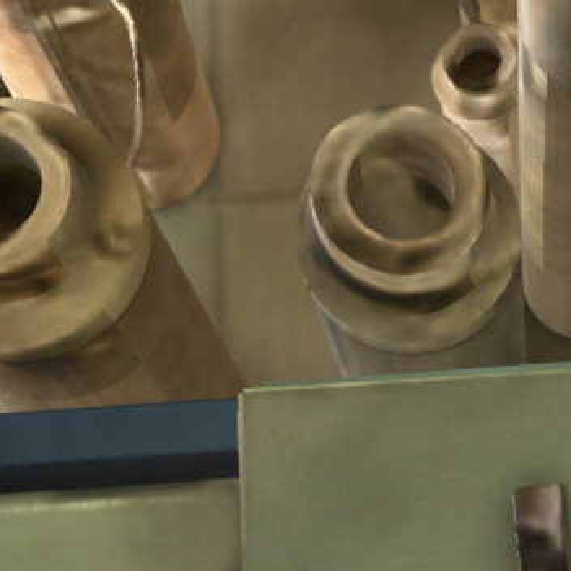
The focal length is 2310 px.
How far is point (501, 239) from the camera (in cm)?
112.0
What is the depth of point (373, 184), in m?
1.130
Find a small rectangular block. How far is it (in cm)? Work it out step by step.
Pixel: (534, 553)
Edge pixels: (519, 551), (566, 546)
Size in pixels = sqrt((566 - 519)**2 + (551 - 546)**2) = 47 px
Actual size ~ 1.4 cm
Depth = focal length * actual size / size in pixels = 2310 * 1.4 / 47 = 68.8 cm
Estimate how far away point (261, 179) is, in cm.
168.1
